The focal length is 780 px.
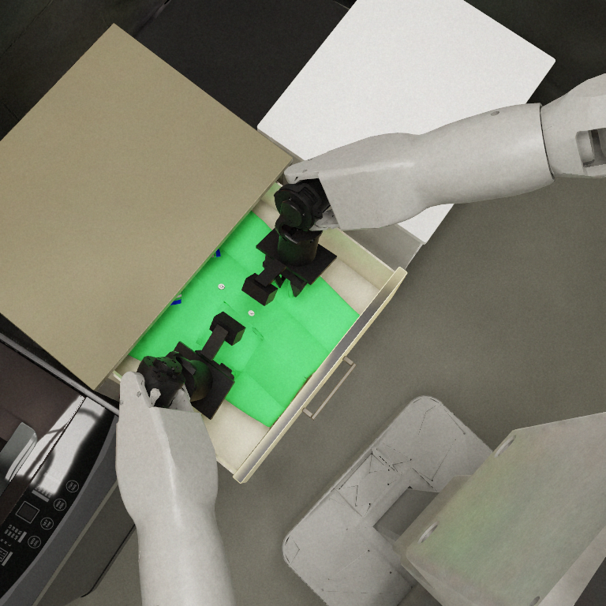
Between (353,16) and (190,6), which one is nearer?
(353,16)

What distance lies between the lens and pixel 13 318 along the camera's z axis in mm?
1107

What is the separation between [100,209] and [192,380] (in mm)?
301

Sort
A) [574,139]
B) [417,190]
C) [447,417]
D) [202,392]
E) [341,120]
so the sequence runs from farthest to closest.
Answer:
1. [447,417]
2. [341,120]
3. [202,392]
4. [417,190]
5. [574,139]

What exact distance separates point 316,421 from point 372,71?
88.1 cm

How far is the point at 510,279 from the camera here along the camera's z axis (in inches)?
82.93

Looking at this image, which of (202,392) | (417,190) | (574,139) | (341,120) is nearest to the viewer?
(574,139)

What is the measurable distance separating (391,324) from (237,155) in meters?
1.000

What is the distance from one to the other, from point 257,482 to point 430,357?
551mm

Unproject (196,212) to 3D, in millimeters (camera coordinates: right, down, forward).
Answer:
(-156, -133, 1148)

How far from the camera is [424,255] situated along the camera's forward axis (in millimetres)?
2114

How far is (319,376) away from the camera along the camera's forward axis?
1120 mm

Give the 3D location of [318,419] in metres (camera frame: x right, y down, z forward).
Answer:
(0.040, 0.299, 2.012)

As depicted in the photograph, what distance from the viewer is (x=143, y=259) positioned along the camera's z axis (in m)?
1.131

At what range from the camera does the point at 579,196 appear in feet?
7.097

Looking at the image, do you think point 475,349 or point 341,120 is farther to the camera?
point 475,349

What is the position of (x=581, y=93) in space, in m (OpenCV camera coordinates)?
(0.307, -0.231, 0.864)

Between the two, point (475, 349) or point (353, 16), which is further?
point (475, 349)

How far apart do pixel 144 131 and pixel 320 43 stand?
120.7 centimetres

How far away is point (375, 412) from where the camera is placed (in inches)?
79.52

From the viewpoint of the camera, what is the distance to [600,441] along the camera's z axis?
0.557 m

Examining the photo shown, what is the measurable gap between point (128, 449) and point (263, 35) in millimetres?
1609

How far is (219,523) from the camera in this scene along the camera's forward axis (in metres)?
1.949
